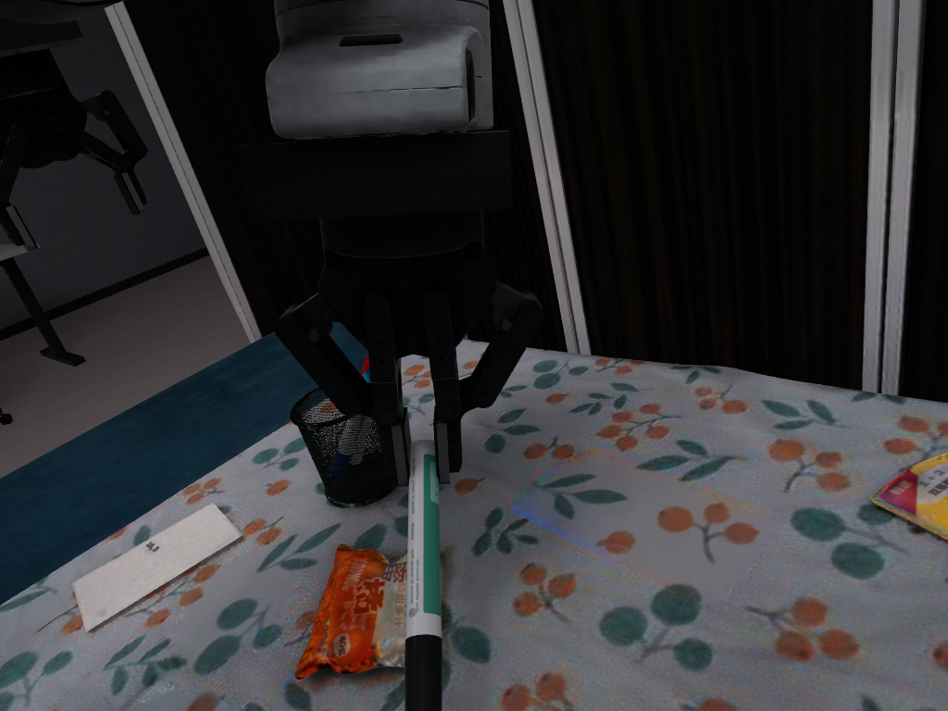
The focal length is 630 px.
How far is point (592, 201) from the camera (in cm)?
101.5
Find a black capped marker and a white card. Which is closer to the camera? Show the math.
Black capped marker: at (421, 455), depth ≈ 33.1 cm
White card: at (103, 596), depth ≈ 57.4 cm
Depths: 33.1 < 57.4
Closer: black capped marker
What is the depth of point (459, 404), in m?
0.313
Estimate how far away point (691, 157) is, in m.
0.864
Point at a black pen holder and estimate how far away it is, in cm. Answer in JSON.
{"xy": [363, 492], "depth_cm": 62.2}
